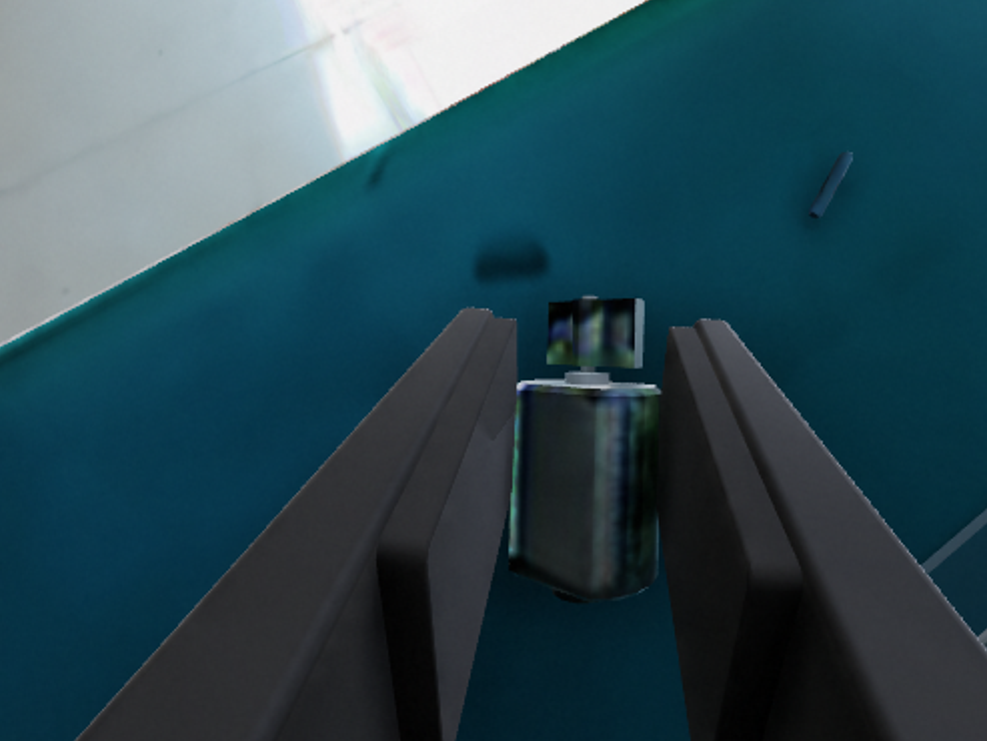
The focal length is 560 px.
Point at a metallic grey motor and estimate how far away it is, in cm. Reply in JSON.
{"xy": [607, 519], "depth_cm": 6.6}
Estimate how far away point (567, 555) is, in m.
0.07
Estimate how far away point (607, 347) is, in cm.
7.3
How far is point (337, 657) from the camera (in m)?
0.03
